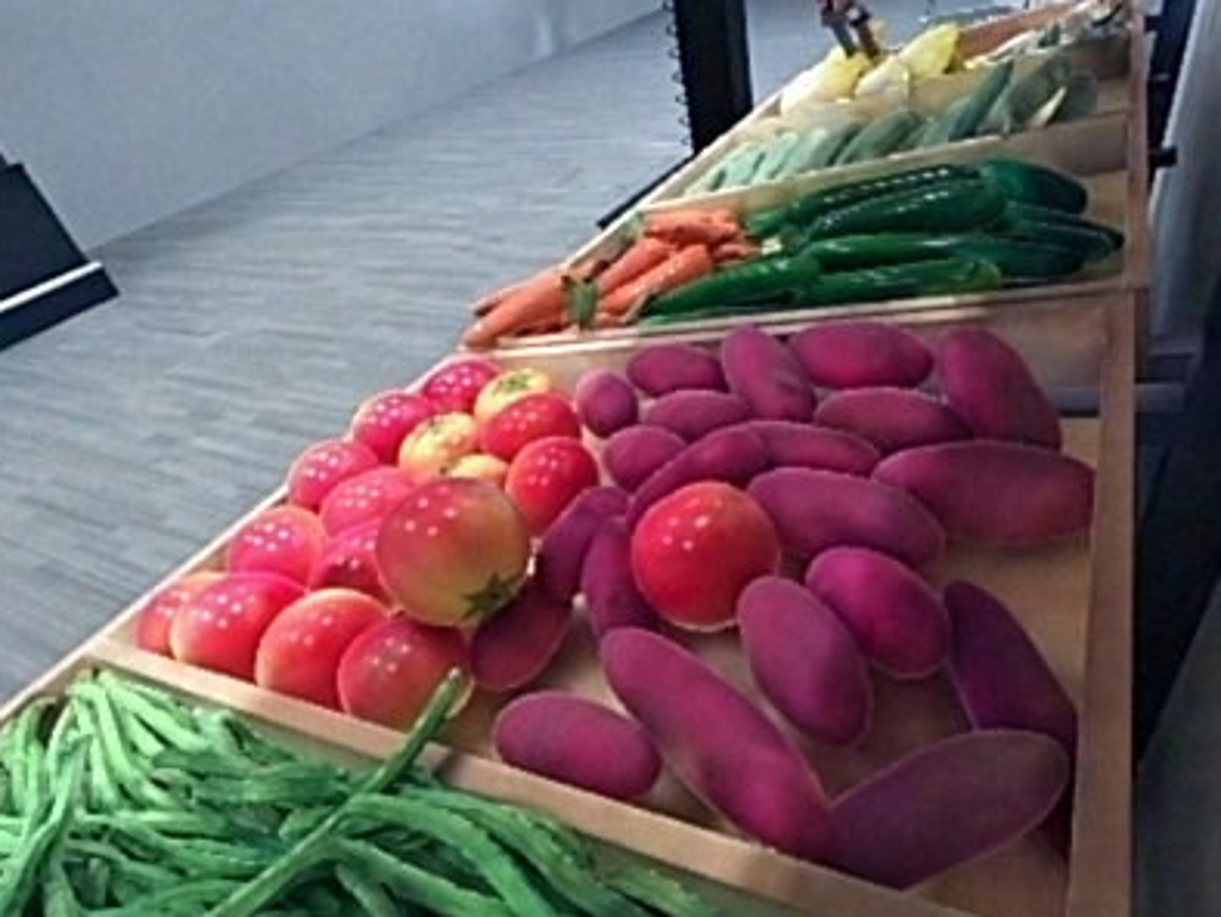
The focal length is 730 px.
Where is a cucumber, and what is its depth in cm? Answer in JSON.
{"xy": [847, 255], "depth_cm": 64.2}
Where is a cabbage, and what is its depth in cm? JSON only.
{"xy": [931, 60], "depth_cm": 111.4}
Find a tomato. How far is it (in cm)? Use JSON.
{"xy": [683, 549], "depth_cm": 35.9}
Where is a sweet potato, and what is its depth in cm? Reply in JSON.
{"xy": [866, 580], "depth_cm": 32.9}
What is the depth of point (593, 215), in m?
3.059
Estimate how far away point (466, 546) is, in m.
0.365
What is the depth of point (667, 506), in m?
0.378
